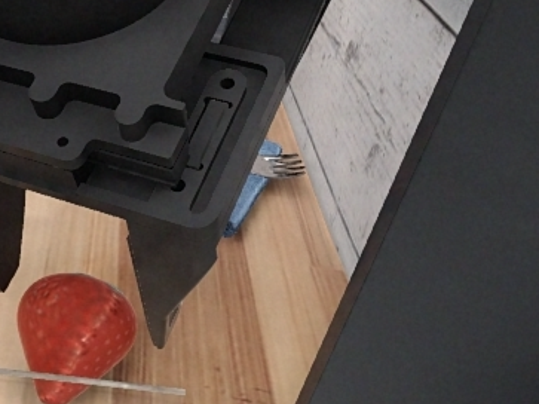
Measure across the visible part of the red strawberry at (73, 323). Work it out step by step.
True size ≈ 4.0 cm
Opposite edges: (16, 317), (136, 331)
Size in pixels = √((136 - 16)² + (331 - 317)²) = 121 px
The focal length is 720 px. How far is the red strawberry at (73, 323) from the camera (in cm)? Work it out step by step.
Distance = focal length · true size / size in pixels = 720 · 4.0 / 121 = 23.8 cm
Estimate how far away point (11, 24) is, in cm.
15.1
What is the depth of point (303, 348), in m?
0.297
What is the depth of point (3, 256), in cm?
23.6
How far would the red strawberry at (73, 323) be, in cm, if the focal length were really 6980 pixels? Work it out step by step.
Distance = focal length · true size / size in pixels = 6980 · 4.0 / 121 = 230.7 cm
